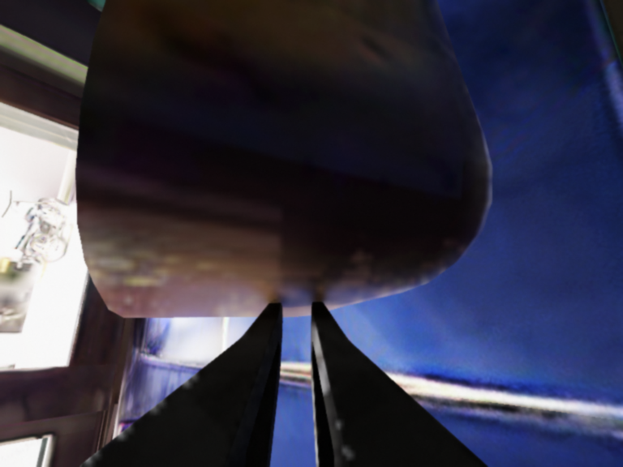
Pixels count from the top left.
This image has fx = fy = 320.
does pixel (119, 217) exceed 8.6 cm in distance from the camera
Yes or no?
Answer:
No.
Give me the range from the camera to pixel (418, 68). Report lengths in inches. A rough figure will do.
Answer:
Close to 3 in.
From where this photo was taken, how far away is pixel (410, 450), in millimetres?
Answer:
It's roughly 45 mm from the lens.
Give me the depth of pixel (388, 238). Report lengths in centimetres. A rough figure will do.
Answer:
It's about 7 cm away.
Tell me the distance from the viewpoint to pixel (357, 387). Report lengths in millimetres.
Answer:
Pixel (357, 387) sits about 60 mm away.
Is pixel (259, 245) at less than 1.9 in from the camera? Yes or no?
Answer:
No.
